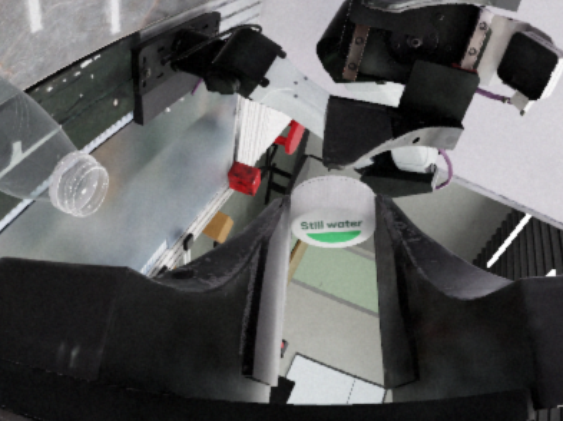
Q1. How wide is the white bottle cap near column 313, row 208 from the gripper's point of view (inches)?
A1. 1.1 in or so.

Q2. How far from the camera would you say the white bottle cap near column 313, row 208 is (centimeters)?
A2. Depth: 13.3 cm.

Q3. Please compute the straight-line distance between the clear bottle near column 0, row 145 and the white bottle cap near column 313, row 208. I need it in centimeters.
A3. Close to 16.7 cm.

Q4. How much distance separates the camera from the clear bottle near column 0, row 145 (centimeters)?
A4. Roughly 15.5 cm.

